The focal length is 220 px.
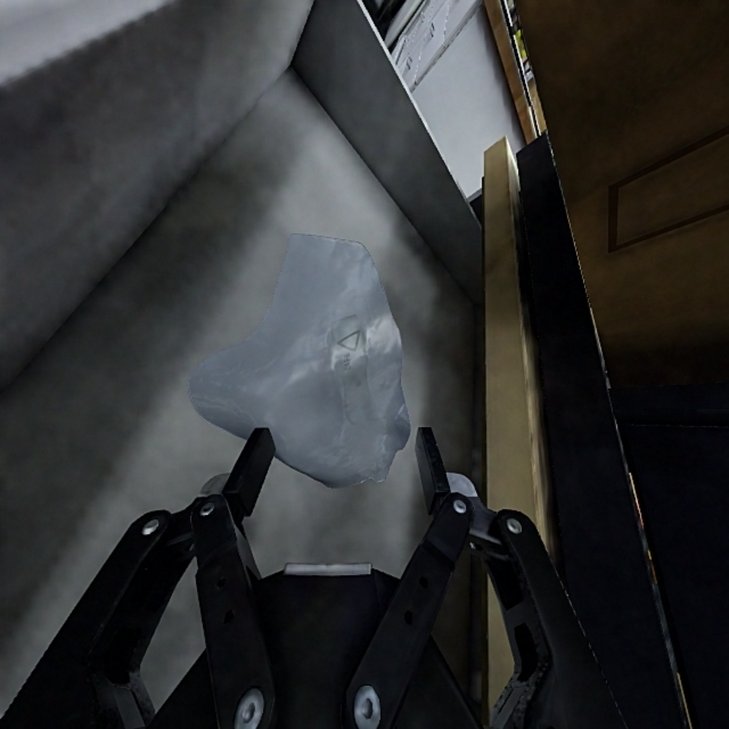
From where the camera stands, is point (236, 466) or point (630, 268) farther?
point (630, 268)

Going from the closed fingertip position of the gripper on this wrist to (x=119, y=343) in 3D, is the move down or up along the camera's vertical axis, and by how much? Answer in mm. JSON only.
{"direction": "up", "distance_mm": 49}

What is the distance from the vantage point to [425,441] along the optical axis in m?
0.118

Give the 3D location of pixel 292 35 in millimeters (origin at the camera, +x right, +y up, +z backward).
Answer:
(-72, 326, -221)

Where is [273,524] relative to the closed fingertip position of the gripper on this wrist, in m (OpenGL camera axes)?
(-0.060, -0.091, -0.034)

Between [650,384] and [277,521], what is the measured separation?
0.352 meters

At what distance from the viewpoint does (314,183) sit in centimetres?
26.4

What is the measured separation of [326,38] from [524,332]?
1.253 ft

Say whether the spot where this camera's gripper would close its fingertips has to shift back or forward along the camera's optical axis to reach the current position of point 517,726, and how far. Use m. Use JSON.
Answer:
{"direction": "back", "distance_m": 0.091}

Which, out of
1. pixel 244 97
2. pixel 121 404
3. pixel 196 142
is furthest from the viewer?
pixel 244 97

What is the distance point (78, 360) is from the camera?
0.406 ft

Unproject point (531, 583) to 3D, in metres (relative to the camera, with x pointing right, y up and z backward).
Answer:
(0.052, -0.069, -0.070)

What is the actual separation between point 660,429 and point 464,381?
306 mm

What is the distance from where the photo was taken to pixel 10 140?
0.059 m

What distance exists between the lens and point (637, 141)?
0.095 metres

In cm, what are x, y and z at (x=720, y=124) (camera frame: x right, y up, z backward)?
(13.7, 9.2, -8.6)

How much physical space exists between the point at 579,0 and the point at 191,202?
0.230m

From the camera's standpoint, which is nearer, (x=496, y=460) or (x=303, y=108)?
(x=496, y=460)

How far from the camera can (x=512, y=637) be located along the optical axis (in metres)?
0.075

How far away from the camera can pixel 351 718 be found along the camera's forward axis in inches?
1.92

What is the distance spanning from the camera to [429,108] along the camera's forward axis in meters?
1.108

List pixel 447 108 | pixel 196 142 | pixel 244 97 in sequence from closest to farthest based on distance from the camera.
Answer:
pixel 196 142 < pixel 244 97 < pixel 447 108

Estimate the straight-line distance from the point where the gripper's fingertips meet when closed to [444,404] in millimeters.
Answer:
290

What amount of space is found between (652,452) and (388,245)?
1.157ft

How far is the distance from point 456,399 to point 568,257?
266mm

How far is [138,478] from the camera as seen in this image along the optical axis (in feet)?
0.433

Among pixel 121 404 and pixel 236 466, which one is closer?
pixel 236 466
